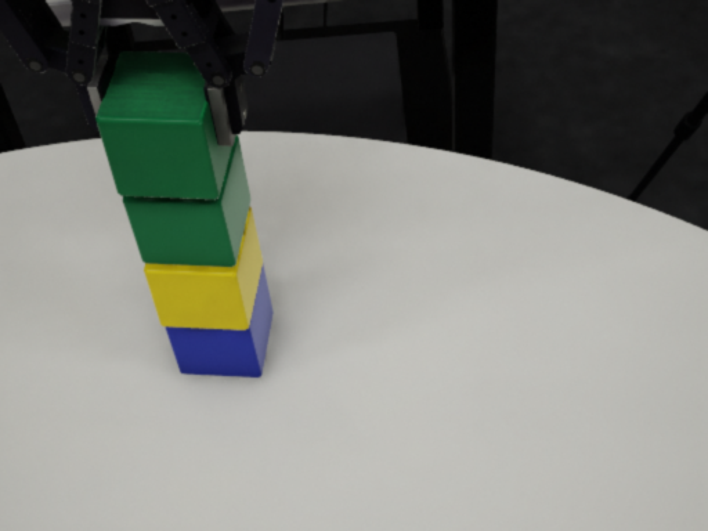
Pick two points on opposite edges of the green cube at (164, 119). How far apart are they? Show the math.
Actual span ≈ 6.8 cm
Endpoints: (161, 197), (167, 52)
Span in the image = √((167 - 161)² + (197 - 52)²) = 145 px
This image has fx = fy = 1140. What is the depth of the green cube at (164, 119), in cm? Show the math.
Depth = focal length × actual span / span in the image = 1140 × 6.8 / 145 = 53.5 cm
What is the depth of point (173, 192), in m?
0.539
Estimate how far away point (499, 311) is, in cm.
68.5
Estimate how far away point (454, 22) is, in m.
1.099
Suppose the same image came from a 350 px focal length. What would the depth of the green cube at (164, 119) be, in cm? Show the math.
Depth = focal length × actual span / span in the image = 350 × 6.8 / 145 = 16.4 cm
